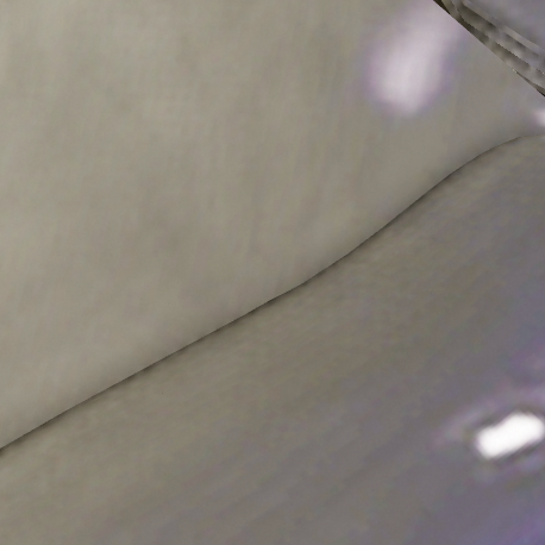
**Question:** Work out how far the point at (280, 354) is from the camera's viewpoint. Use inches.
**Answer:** 31

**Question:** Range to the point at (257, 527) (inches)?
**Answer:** 29

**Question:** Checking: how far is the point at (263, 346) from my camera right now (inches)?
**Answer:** 31

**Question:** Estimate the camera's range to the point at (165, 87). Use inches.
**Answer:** 34

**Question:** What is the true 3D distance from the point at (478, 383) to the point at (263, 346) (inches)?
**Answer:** 2

